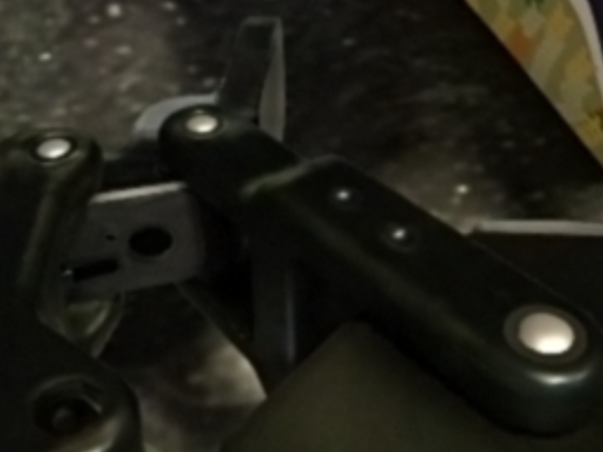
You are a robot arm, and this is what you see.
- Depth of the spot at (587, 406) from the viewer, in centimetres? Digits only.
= 7.3
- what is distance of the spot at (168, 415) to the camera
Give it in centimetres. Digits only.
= 16.6
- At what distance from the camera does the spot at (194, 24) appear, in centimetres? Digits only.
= 21.0
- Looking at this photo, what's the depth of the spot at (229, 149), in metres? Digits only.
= 0.108
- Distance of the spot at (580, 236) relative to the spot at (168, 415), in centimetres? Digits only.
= 9.5
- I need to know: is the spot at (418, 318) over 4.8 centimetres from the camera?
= Yes
